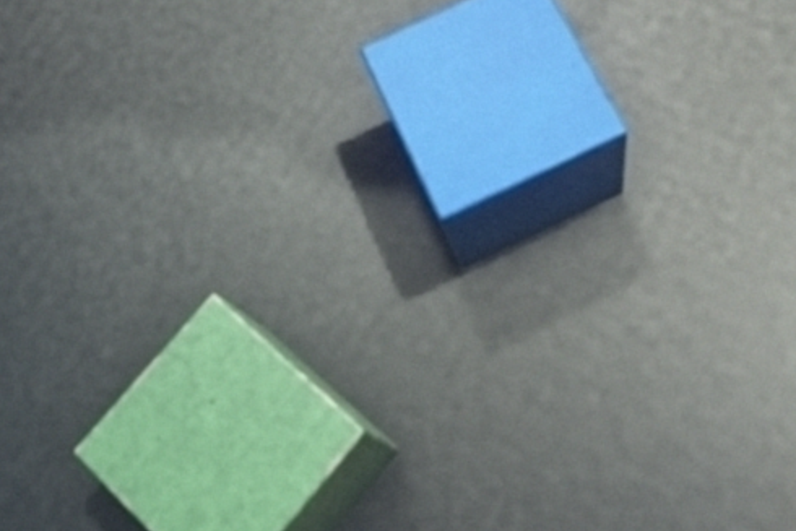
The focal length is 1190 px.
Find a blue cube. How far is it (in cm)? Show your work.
Location: (548, 150)
Endpoints: (411, 159), (594, 72)
Apparent size = √((594 − 411)² + (159 − 72)²) = 203 px
True size ≈ 2.9 cm
Depth = focal length × true size / apparent size = 1190 × 2.9 / 203 = 17.0 cm
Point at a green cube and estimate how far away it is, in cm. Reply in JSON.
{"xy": [255, 492], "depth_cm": 15.4}
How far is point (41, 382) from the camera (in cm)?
19.4
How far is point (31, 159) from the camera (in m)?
0.210
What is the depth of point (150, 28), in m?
0.216
